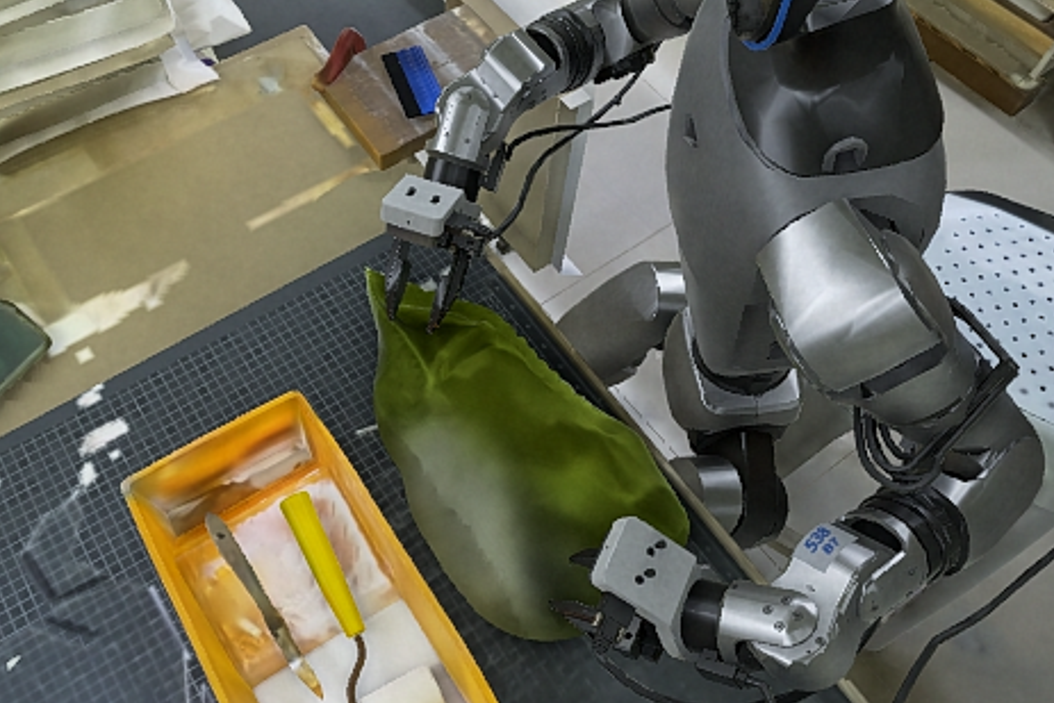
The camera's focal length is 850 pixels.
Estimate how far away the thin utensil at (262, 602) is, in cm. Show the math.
True span ≈ 17.0 cm
Edge pixels: (207, 513), (322, 700)
Span in pixels = sqrt((322 - 207)^2 + (700 - 513)^2) = 220 px
Depth = focal length * true span / span in pixels = 850 * 17.0 / 220 = 65.7 cm
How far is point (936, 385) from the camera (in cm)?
46.8
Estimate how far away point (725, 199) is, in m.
0.508
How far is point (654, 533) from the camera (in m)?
0.537
